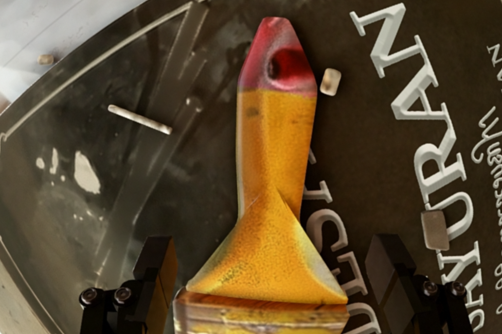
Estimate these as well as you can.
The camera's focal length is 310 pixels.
Q1. Give the lateral move that would center the gripper on the small white rod.
A: left 78 mm
B: right 78 mm
A1. A: left 78 mm

Q2. From the TCP, which is closer: the surface at column 54, row 139 or the small off-white block at column 326, row 85?
A: the small off-white block at column 326, row 85
B: the surface at column 54, row 139
A2. A: the small off-white block at column 326, row 85

Q3. What lateral and vertical jog brings the TCP onto the line toward the orange paint brush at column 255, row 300?
A: left 6 mm; down 63 mm
B: left 6 mm; up 63 mm
A3. A: left 6 mm; down 63 mm

